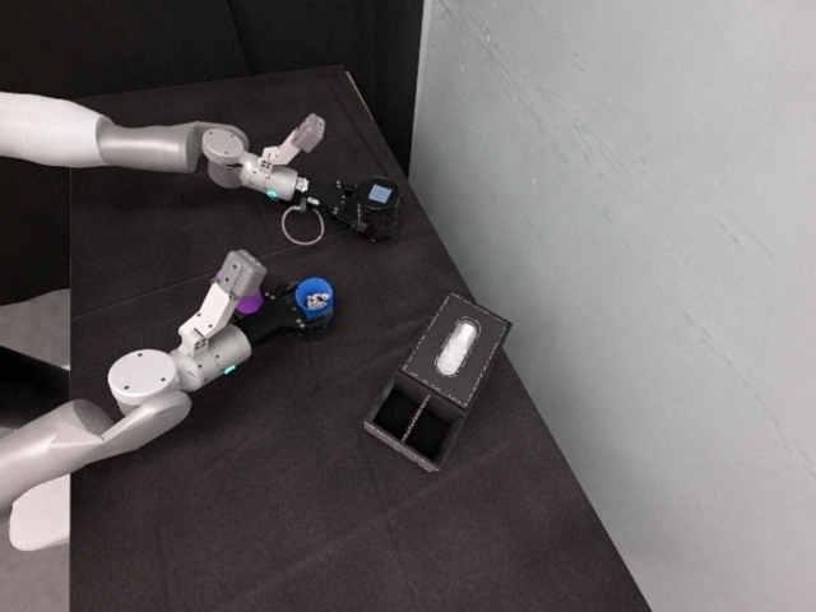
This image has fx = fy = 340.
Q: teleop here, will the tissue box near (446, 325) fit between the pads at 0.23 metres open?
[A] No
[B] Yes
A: [B] Yes
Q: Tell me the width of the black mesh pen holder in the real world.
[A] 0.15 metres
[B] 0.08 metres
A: [B] 0.08 metres
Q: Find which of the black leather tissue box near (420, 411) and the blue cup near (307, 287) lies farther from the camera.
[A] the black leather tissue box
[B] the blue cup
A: [B] the blue cup
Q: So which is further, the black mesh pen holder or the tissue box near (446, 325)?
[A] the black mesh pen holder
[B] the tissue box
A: [A] the black mesh pen holder
